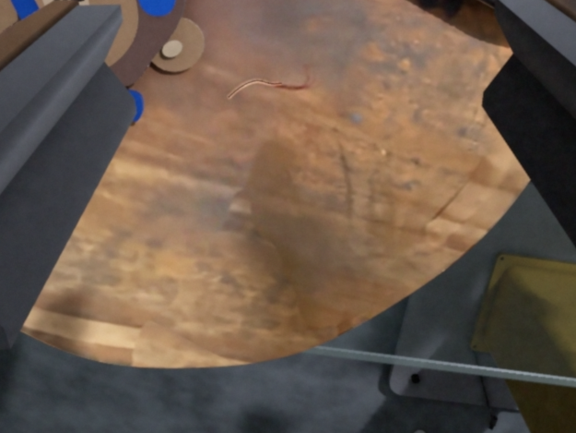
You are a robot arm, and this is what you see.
The z-distance from the camera to point column 254, row 189 is 299 millimetres.
Point column 29, row 94 has a depth from the camera of 79 millimetres.
In camera coordinates, point column 19, row 348 has a depth of 1251 millimetres.
The camera sees point column 338, row 76 at a depth of 280 millimetres.
Of point column 130, row 380 and point column 22, row 318, the one in front from the camera's view is point column 22, row 318.
Looking through the camera, point column 235, row 50 is about 276 millimetres away.
The real-world distance between point column 338, row 76 and point column 130, row 380 is approximately 1114 millimetres.
